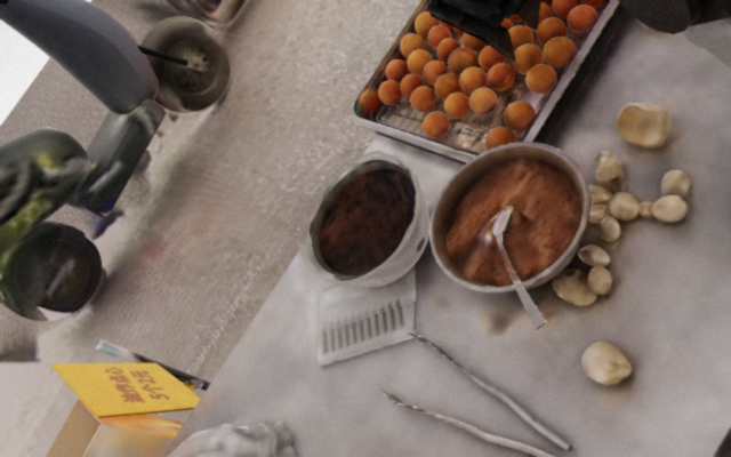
1. Depth check: which is nearer the camera, the spot at 222,377 or the spot at 508,75?
the spot at 508,75
2. Depth check: which is nearer the camera, the spot at 186,434 or the fried ball at 506,78?
the fried ball at 506,78
3. Depth check: which is nearer the camera, the spot at 674,424 or the white rectangular slab at 376,323?
the spot at 674,424
4. Depth check: which is nearer the camera, the spot at 603,64 or the spot at 699,191?
the spot at 699,191
5. is the camera less than 1500 millimetres away from the spot at 633,197
Answer yes or no.
yes
6. Estimate the true distance between the fried ball at 506,78 and the white rectangular slab at 376,323.
367 millimetres
7. Say how far the spot at 603,64 is from the spot at 699,191.
222 millimetres
